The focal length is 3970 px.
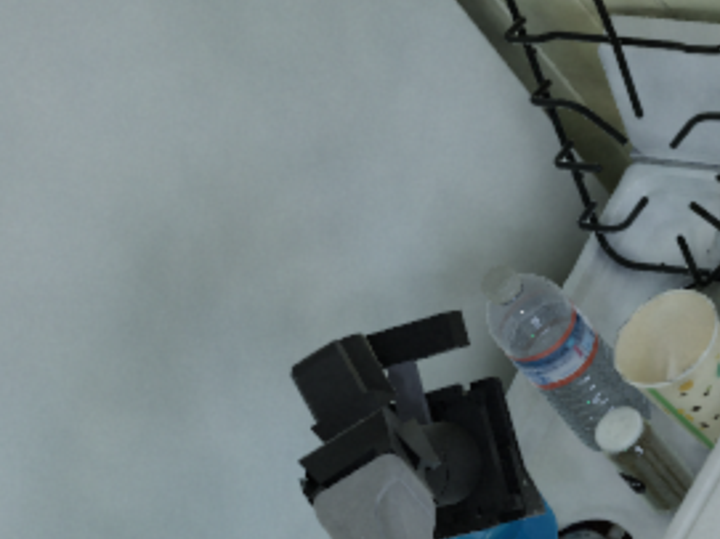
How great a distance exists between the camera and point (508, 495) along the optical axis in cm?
271.7

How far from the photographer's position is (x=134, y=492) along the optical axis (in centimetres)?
288.5

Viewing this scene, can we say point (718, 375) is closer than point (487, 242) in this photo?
Yes

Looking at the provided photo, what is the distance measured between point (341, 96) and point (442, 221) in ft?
0.519

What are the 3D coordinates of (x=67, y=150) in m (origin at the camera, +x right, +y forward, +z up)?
(-0.207, 2.808, 0.085)

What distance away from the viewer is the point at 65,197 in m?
2.809

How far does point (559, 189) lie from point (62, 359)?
565 millimetres

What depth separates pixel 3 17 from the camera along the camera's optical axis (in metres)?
2.752

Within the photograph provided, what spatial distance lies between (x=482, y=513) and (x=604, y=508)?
314mm

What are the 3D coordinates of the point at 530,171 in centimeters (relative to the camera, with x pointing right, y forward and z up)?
(13.7, 319.4, 7.9)

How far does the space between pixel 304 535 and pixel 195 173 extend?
308mm

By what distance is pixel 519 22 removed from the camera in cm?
305.1

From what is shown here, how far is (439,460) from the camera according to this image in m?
2.660

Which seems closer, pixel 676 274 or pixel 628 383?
pixel 628 383

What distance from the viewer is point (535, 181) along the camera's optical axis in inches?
125.99

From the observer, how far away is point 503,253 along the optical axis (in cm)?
317.7

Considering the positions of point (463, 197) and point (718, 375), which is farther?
point (463, 197)
